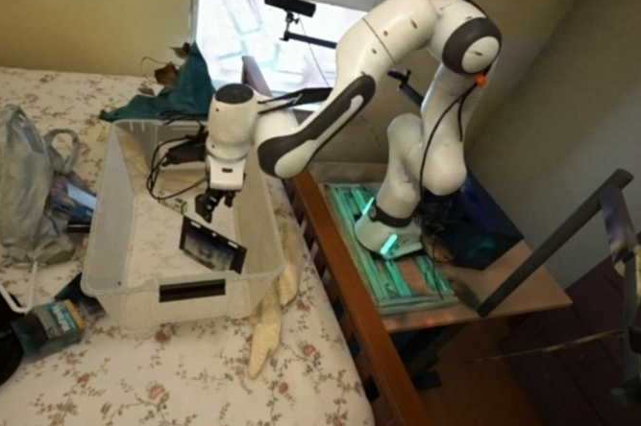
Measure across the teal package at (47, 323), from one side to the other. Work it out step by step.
Real size: about 9.8 cm
Edges: (42, 305), (56, 349)
Size in pixels = sqrt((56 - 42)^2 + (349 - 305)^2) = 46 px
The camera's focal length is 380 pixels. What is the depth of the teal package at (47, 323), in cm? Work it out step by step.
Distance = focal length * real size / size in pixels = 380 * 9.8 / 46 = 81.0 cm
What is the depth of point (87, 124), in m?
1.39
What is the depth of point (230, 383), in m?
0.84
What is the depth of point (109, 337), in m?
0.87
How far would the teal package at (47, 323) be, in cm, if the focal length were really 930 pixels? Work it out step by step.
Distance = focal length * real size / size in pixels = 930 * 9.8 / 46 = 198.1 cm
